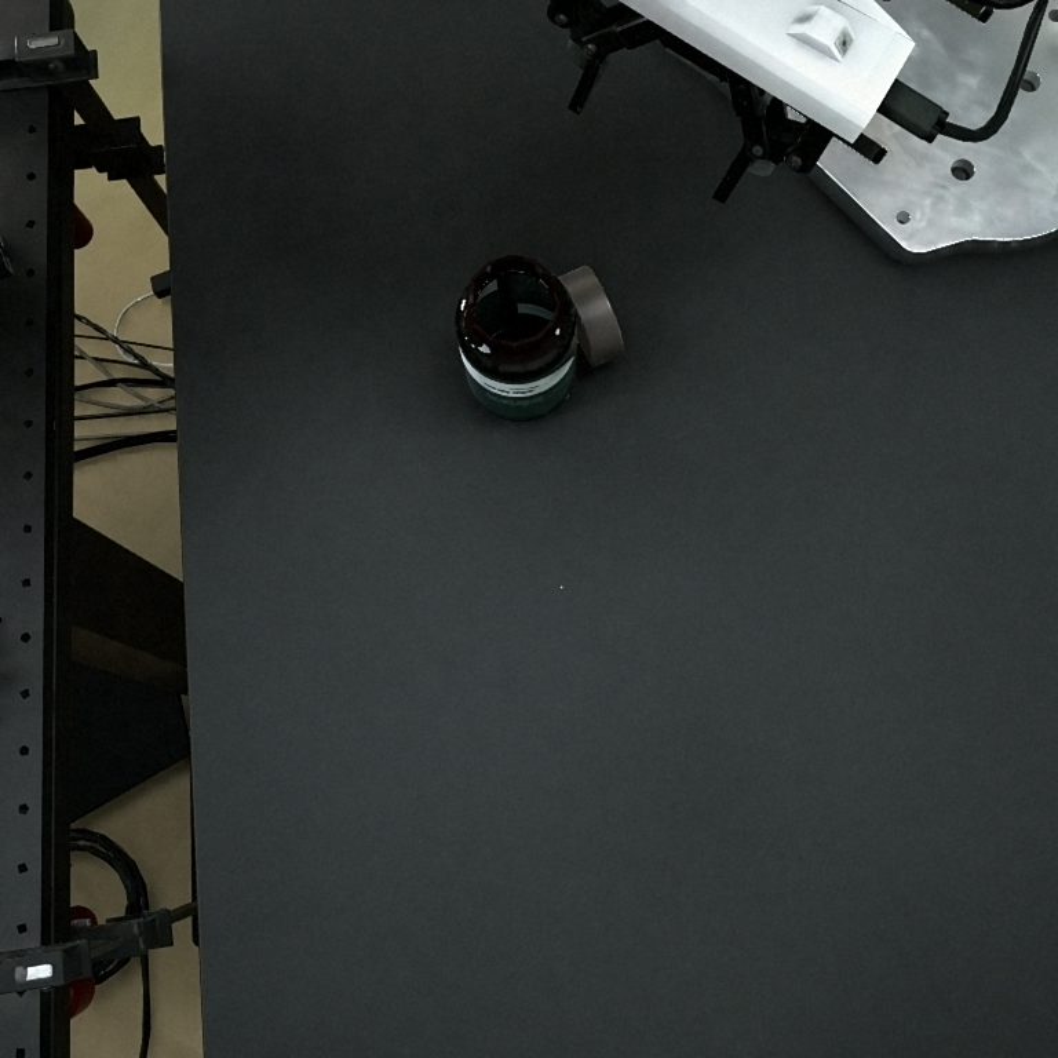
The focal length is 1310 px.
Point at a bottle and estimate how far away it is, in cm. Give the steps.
Location: (520, 376)
Edge pixels: (457, 338), (577, 338)
Size in pixels = 577 - 457 = 120 px
True size ≈ 6.2 cm
Depth = focal length · true size / size in pixels = 1310 · 6.2 / 120 = 67.7 cm
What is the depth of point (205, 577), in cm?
75.0
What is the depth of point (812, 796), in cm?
71.5
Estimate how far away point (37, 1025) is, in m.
0.660
